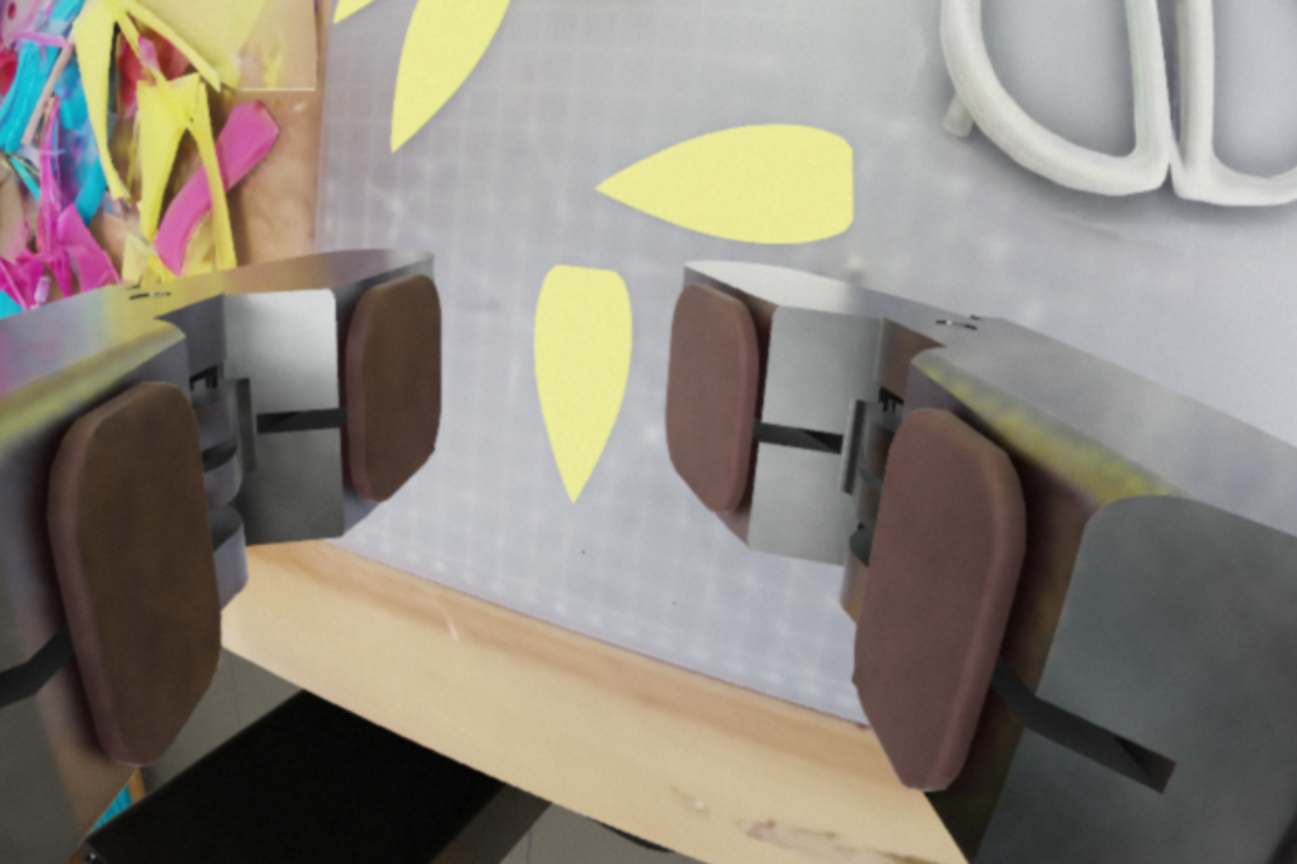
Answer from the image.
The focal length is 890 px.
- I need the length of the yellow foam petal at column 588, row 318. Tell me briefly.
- I'd say 54 millimeters.
